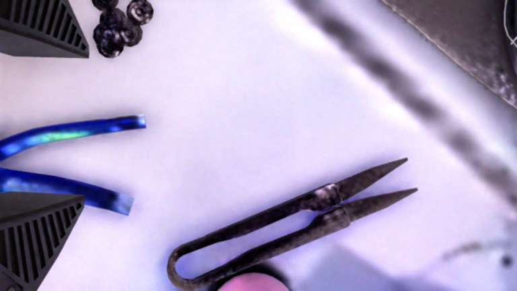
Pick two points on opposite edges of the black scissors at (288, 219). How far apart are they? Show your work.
Actual size ≈ 1.9 cm
Edge pixels: (281, 202), (299, 246)
Size in the image = √((299 - 281)² + (246 - 202)²) = 48 px
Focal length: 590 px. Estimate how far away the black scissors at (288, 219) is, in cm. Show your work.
Distance from the camera = focal length × actual size / size in the image = 590 × 1.9 / 48 = 23.4 cm
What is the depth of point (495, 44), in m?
0.252
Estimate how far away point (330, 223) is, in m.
0.238
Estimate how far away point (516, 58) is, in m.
0.246
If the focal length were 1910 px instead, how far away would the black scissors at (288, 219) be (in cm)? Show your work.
Distance from the camera = focal length × actual size / size in the image = 1910 × 1.9 / 48 = 75.6 cm
